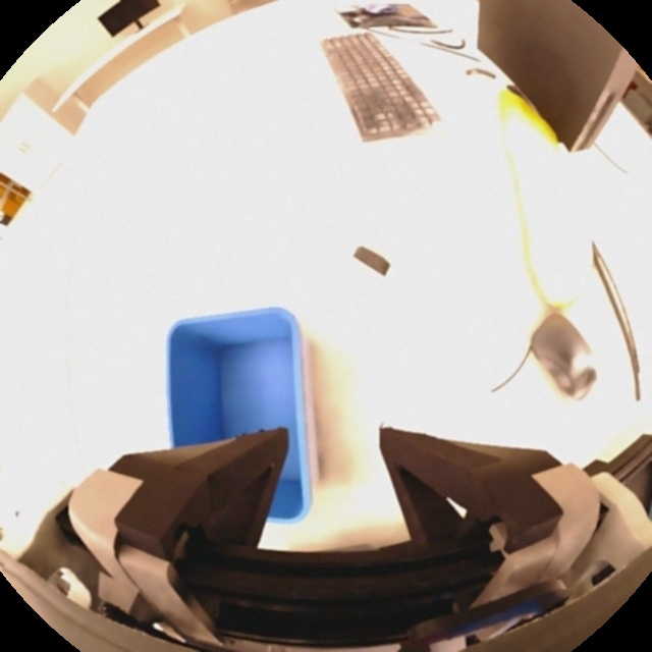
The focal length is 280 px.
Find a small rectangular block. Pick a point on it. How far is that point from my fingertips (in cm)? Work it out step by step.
Where the fingertips would meet: pixel (334, 438), depth ≈ 11.8 cm
Small rectangular block: pixel (367, 258), depth ≈ 27.4 cm
Ahead = object depth - fingertip depth = 27.4 - 11.8 = 15.6 cm
Right of the fingertips ≈ 3.8 cm
Down from the fingertips ≈ -11.8 cm
Distance = sqrt(ahead^2 + right^2 + down^2) = sqrt(15.6^2 + 3.8^2 + (-11.8)^2) = 19.9 cm
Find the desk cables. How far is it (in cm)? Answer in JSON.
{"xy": [638, 380], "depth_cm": 18.9}
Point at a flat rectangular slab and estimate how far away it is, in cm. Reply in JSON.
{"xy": [382, 19], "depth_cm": 39.1}
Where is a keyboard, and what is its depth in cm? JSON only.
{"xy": [373, 88], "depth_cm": 32.5}
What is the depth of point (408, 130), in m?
0.30
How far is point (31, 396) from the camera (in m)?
0.38
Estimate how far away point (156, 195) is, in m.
0.38
